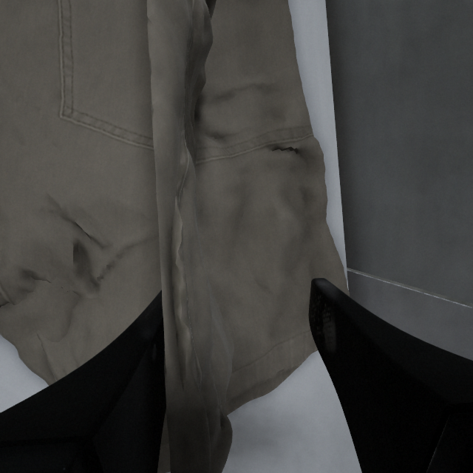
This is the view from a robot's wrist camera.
**Question:** Operator check: the surface at x=214, y=308 left or right of TCP?
**Answer:** left

**Question:** Operator check: the surface at x=2, y=160 left or right of TCP?
**Answer:** left

**Question:** I'd like the distance from the camera to the surface at x=243, y=406. Give it in cm. Just the number.
**Answer:** 24.7

**Question:** if the hand moves 12 centimeters straight ahead, does it still fall short of the surface at x=2, y=160
**Answer:** No

